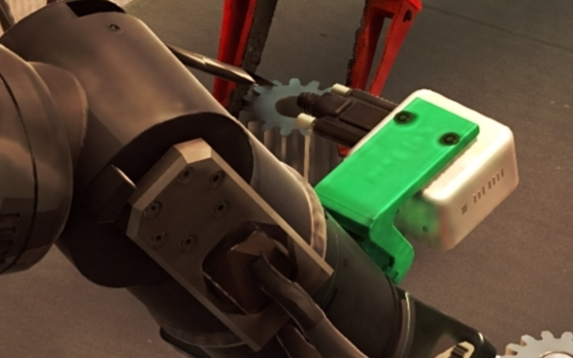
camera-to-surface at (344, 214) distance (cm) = 114
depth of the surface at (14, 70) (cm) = 99
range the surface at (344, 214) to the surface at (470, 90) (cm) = 40
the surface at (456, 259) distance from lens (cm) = 142
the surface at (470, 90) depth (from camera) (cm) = 153
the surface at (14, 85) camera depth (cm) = 98
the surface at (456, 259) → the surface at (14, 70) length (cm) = 45
